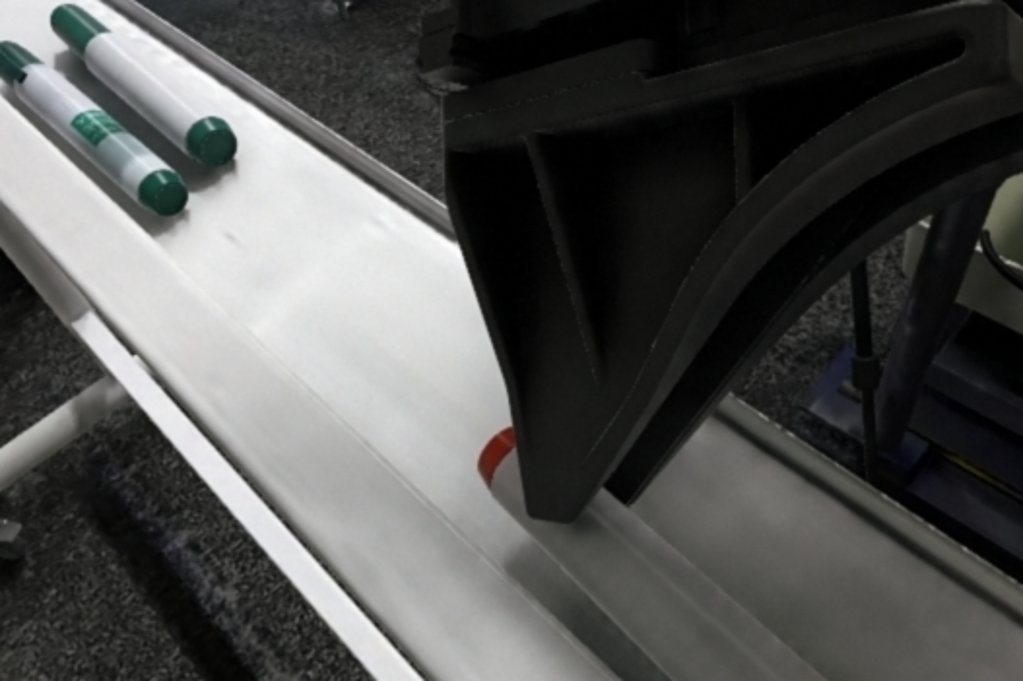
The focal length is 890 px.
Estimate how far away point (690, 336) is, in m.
0.152
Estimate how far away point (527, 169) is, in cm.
17.7
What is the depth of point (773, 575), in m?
0.201
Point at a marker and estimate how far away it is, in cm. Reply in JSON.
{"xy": [725, 645], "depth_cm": 15.9}
